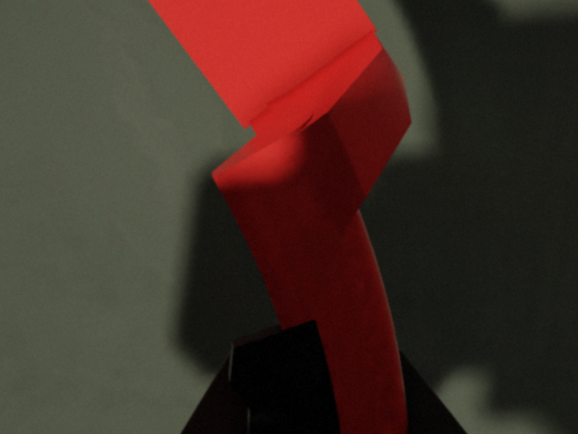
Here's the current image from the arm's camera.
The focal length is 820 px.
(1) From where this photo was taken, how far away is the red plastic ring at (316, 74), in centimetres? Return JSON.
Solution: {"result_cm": 10.9}
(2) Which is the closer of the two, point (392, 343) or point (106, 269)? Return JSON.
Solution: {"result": "point (392, 343)"}
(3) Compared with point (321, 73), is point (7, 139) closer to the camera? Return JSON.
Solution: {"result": false}
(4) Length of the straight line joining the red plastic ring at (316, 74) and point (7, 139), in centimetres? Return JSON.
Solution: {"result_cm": 16.3}
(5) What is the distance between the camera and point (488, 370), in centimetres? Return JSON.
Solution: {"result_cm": 27.9}
